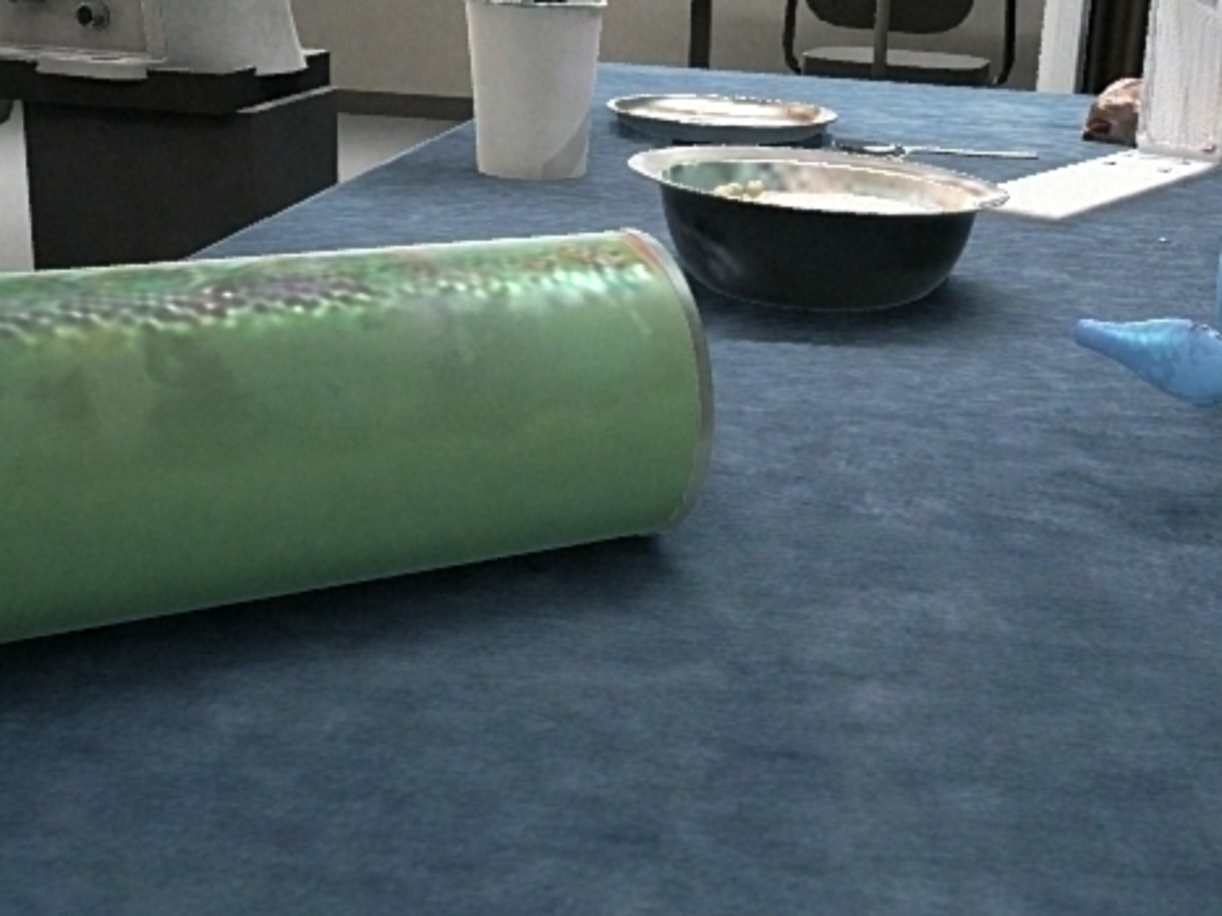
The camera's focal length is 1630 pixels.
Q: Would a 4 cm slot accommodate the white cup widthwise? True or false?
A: False.
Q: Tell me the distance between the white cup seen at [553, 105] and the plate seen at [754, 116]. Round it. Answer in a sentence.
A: I'd say 28 cm.
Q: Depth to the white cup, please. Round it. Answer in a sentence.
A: It's about 78 cm away.
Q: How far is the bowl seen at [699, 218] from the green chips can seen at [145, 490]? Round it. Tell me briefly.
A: Roughly 30 cm.
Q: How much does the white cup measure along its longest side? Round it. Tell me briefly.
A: Best guess, 8 cm.
